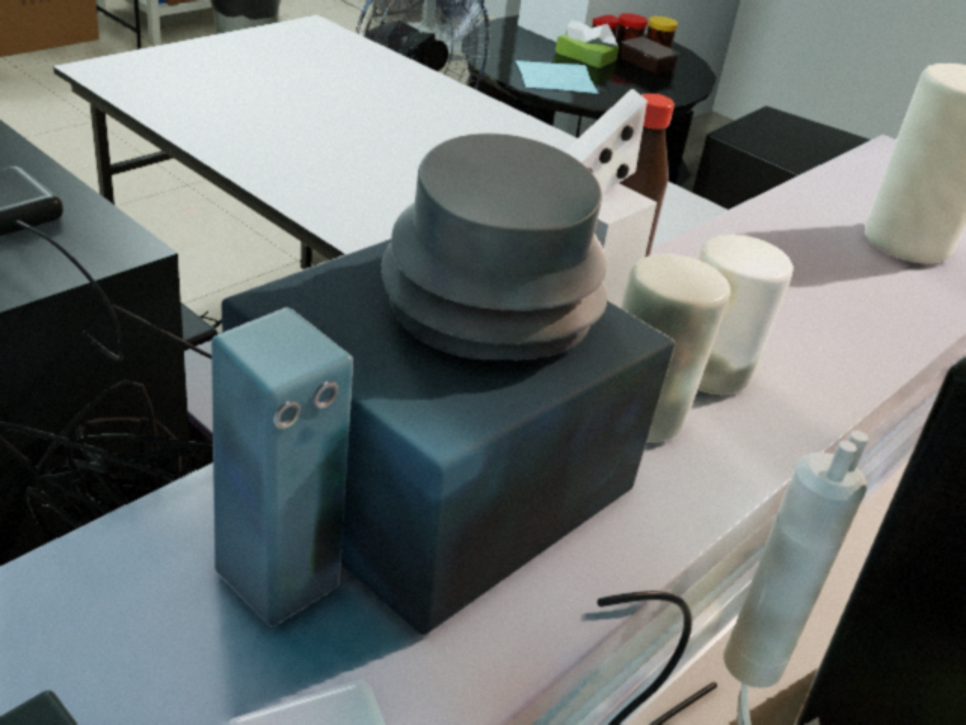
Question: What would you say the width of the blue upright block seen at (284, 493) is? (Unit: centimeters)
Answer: I'd say 9.4 cm.

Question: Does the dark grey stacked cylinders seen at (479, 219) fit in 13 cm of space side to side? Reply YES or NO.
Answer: NO

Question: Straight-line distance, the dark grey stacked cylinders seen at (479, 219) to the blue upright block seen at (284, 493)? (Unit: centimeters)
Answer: Around 22.6 cm.

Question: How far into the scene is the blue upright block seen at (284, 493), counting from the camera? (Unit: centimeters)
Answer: I'd say 69.5 cm.

